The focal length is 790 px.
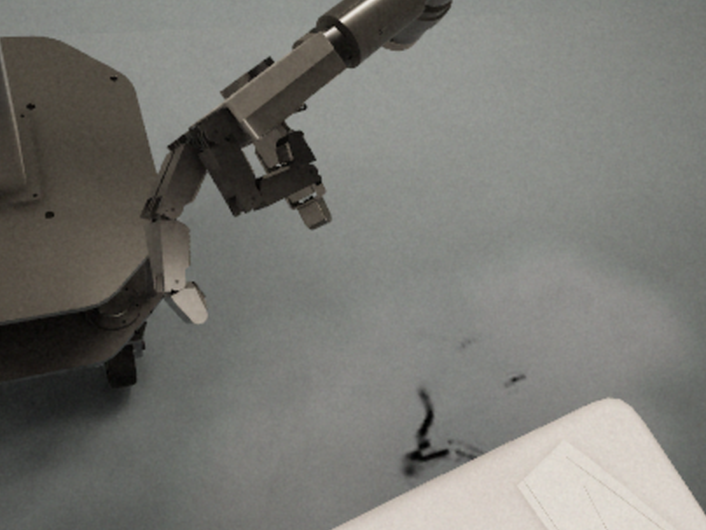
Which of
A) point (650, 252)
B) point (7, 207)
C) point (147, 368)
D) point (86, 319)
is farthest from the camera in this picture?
point (650, 252)

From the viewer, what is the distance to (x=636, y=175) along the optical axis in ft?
7.022

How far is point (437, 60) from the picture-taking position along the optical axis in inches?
87.84

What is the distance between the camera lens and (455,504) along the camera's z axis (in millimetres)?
743

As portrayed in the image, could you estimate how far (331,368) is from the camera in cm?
163.3

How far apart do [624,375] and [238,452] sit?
2.887 feet

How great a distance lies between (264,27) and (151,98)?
409 mm

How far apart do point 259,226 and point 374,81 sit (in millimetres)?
593

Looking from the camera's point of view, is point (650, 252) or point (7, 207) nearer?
point (7, 207)

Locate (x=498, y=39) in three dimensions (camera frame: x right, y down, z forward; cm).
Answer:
(44.2, -68.3, 234.4)

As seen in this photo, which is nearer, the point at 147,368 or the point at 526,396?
the point at 147,368

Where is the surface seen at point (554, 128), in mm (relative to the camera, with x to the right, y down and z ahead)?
(571, -386, 2177)

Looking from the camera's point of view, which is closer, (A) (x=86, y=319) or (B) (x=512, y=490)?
(B) (x=512, y=490)

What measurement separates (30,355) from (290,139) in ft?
2.807

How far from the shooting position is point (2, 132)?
1.115 m

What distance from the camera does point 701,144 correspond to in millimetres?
2276

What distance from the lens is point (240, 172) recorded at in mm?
577

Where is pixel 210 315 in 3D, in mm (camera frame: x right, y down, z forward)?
(-286, 103, 1648)

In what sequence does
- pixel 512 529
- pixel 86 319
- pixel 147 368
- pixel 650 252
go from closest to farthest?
pixel 512 529
pixel 86 319
pixel 147 368
pixel 650 252

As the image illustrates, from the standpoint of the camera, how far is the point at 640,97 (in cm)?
233.8

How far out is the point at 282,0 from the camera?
2230 mm

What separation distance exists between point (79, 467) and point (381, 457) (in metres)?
0.541

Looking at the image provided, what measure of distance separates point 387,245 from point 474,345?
31.0cm
